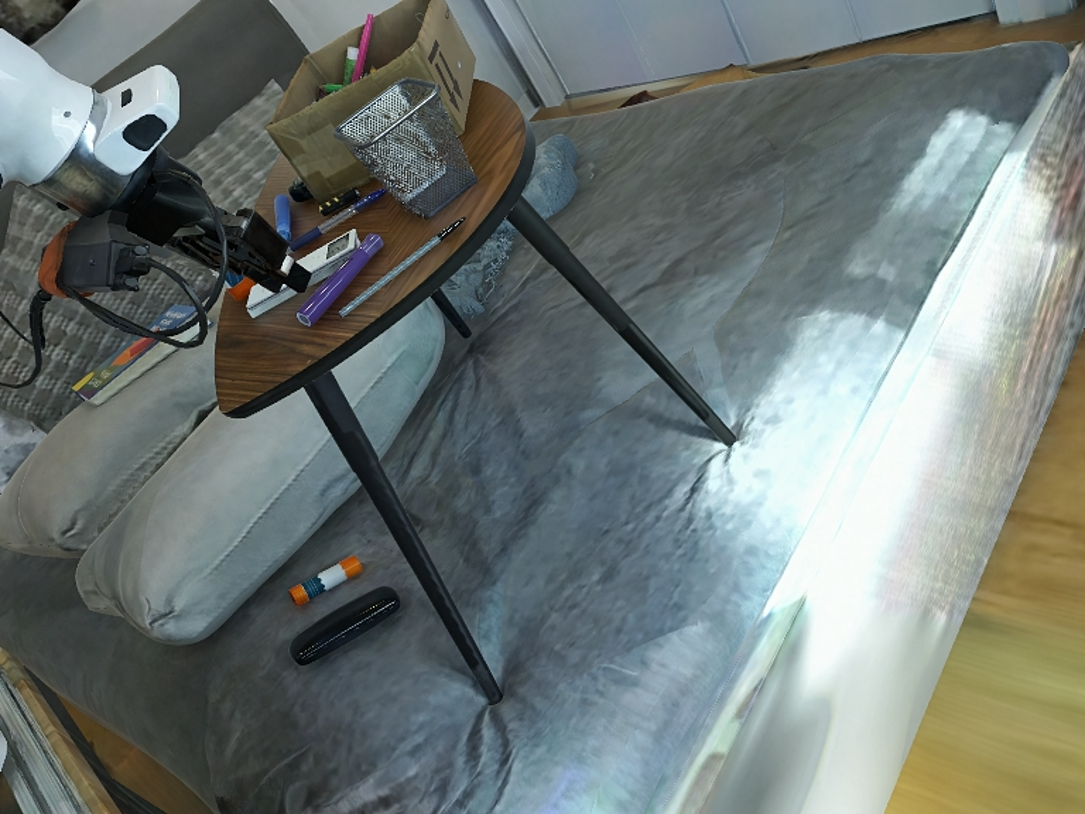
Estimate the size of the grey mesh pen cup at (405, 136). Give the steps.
True size ≈ 13.3 cm
Opposite edges: (375, 97), (454, 199)
Apparent size = √((454 − 375)² + (199 − 97)²) = 129 px
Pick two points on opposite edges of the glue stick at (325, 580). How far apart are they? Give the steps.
True size ≈ 8.1 cm
Opposite edges: (292, 598), (344, 571)
Apparent size = √((344 − 292)² + (598 − 571)²) = 59 px
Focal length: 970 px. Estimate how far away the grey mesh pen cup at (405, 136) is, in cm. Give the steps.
Depth = focal length × true size / apparent size = 970 × 13.3 / 129 = 100.0 cm
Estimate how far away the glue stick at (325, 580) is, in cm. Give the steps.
Depth = focal length × true size / apparent size = 970 × 8.1 / 59 = 133.2 cm
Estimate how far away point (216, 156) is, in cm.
243.7
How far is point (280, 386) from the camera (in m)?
0.859
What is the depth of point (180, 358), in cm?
164.9
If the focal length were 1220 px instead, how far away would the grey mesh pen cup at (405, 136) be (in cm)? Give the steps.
Depth = focal length × true size / apparent size = 1220 × 13.3 / 129 = 125.8 cm
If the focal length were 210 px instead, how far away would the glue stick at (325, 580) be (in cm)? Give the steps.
Depth = focal length × true size / apparent size = 210 × 8.1 / 59 = 28.8 cm
